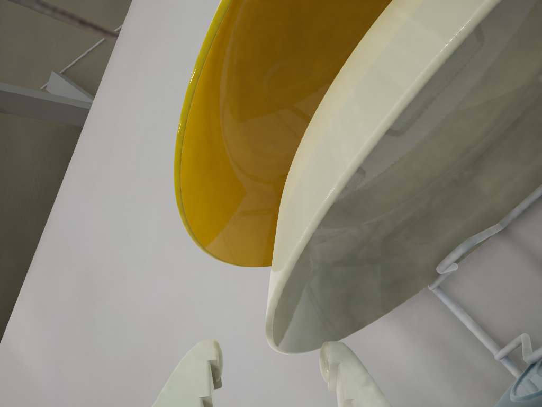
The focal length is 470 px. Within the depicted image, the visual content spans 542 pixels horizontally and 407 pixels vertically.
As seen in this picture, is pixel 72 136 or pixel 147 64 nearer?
pixel 147 64

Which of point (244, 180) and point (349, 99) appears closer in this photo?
point (349, 99)

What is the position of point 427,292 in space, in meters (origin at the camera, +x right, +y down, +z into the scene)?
(0.091, 0.052, 0.275)

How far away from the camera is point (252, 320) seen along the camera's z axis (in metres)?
0.34

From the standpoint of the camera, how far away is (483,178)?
0.23m

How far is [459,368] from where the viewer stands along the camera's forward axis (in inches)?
10.45

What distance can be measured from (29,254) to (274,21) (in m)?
1.83

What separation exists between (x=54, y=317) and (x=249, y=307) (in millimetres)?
235

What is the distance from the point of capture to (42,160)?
5.565 feet

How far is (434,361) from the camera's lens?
0.895 ft

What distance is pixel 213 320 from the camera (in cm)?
35.9

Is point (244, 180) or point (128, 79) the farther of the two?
point (128, 79)

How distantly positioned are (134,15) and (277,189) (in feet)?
0.92

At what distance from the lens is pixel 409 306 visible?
28.0cm

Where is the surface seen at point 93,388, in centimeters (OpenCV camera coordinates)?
(-16.2, 16.9, 43.1)

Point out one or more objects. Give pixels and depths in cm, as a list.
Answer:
- wire plate rack (449, 260): 17.1 cm

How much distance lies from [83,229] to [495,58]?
38.6 cm

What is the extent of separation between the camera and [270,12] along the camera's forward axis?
14.2cm
